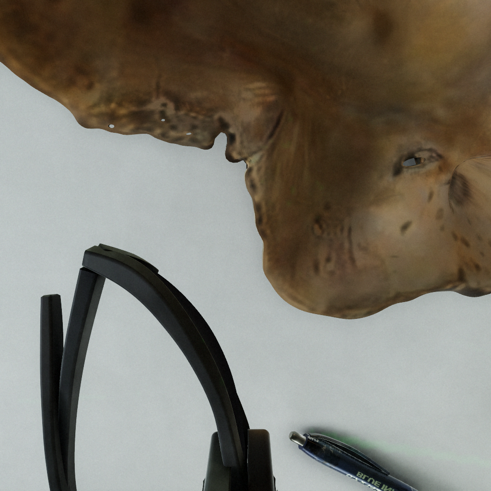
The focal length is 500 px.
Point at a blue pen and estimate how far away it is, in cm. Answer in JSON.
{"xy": [370, 473], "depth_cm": 26.0}
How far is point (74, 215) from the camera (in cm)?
23.0
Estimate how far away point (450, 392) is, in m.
0.266
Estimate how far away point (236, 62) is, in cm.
19.8
